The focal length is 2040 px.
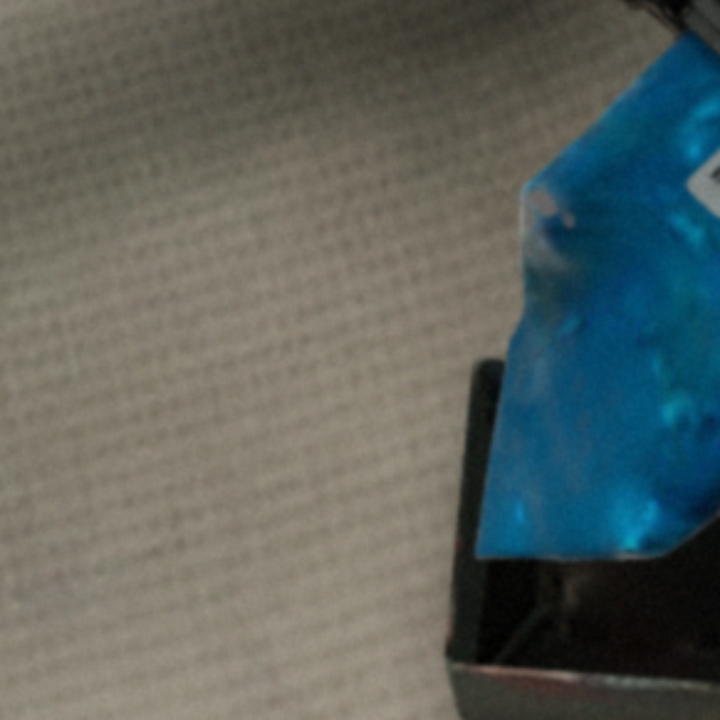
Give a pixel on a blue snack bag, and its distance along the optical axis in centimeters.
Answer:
[627,377], 56.4 centimeters

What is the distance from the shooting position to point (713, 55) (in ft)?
1.854

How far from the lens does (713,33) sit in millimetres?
556

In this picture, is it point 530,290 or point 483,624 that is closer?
point 530,290

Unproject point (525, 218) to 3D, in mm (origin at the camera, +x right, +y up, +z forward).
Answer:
(47, 40, 582)

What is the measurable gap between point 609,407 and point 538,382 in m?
0.047

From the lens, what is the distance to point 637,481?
547mm

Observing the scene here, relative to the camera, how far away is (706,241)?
21.65 inches

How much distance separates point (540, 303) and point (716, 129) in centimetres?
8.6

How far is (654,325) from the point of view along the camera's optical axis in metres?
0.562

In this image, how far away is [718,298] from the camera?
542 mm

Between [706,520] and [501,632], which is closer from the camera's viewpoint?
[706,520]

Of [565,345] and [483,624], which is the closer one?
[565,345]

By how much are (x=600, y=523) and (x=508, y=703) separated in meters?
0.140

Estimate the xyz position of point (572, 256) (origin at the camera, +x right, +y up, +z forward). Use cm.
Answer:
(6.1, 3.0, 58.7)

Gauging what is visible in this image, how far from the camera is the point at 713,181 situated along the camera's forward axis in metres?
0.549

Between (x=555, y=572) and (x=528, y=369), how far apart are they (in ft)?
0.448

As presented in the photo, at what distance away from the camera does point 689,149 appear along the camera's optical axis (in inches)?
21.84
